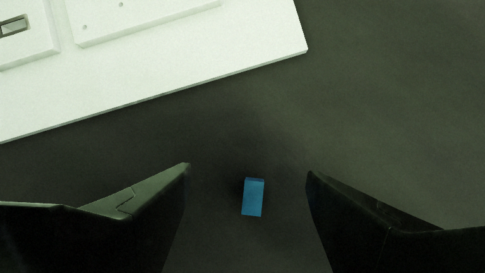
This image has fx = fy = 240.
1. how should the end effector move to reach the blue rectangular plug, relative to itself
right 0.4 centimetres, down 2.4 centimetres and forward 2.8 centimetres
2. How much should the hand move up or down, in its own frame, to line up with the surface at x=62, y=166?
down 2.6 centimetres
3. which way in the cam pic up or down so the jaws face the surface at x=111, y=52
up
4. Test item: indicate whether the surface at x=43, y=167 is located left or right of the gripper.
left
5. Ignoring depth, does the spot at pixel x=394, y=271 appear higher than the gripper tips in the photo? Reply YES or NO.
NO
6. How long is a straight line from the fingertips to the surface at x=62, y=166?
15.5 centimetres
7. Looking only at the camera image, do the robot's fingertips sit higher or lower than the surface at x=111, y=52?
lower
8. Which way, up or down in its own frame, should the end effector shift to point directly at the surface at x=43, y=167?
down
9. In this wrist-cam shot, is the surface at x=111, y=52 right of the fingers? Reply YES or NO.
NO
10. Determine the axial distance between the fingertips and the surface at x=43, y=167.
6.9 centimetres
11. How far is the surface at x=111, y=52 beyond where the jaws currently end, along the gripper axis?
9.0 centimetres
